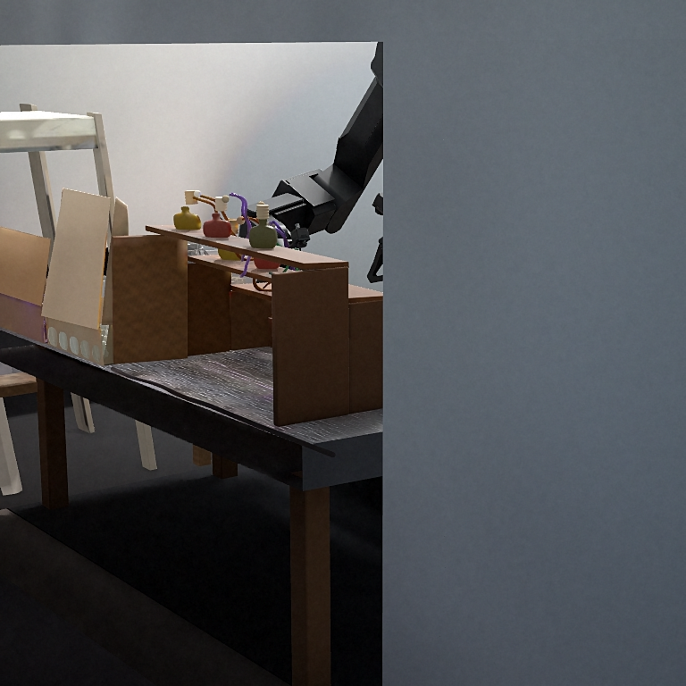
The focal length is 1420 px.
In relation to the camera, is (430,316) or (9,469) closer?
(430,316)

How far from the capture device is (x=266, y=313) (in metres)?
2.38

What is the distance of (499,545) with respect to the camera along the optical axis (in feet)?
4.97

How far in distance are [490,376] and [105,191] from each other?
153.9cm

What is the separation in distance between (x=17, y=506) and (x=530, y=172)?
1.66 metres

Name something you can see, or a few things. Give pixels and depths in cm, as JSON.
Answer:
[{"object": "yellow bottle", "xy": [187, 223], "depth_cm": 219.4}, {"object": "green bottle", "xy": [268, 239], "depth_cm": 200.3}, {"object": "brown display rack", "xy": [155, 290], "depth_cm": 225.7}, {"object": "red bottle", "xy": [225, 231], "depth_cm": 210.9}]

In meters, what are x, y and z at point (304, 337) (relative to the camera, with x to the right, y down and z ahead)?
(-0.052, -0.008, 1.886)

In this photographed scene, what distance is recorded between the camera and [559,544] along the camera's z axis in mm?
1439

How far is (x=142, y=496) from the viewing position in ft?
9.27

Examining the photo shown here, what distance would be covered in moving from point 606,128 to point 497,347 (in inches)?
10.66

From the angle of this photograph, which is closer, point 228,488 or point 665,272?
point 665,272

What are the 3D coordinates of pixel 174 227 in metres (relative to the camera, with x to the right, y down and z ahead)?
(-0.264, -0.182, 2.234)

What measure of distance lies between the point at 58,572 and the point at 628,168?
1.46 meters

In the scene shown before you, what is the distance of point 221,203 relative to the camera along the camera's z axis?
6.916 feet

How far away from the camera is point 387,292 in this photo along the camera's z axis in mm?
1617

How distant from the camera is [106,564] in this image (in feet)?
8.04

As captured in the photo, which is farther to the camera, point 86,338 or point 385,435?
point 86,338

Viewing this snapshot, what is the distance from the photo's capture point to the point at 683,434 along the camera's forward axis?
4.229 feet
